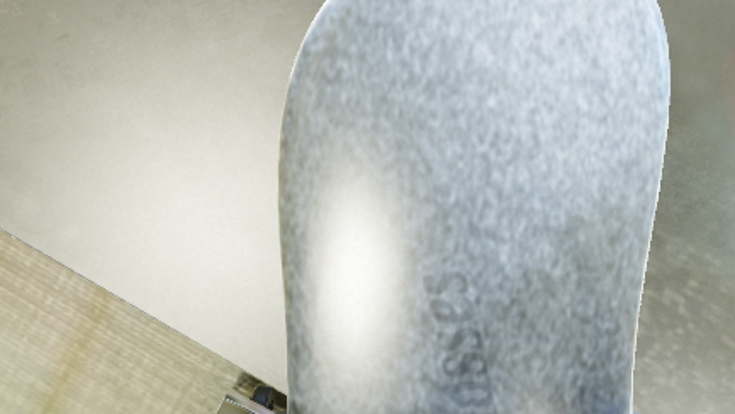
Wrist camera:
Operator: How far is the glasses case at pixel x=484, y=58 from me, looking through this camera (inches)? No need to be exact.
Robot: 5 inches
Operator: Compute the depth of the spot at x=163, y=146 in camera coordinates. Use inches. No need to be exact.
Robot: 11 inches
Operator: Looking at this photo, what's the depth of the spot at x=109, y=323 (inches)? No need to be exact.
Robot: 42 inches
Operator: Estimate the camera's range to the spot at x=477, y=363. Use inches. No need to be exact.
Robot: 5 inches
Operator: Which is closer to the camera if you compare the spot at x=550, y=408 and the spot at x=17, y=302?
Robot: The spot at x=550, y=408
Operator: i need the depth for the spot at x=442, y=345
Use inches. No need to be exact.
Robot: 5 inches
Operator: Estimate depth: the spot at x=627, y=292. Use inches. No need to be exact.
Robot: 5 inches
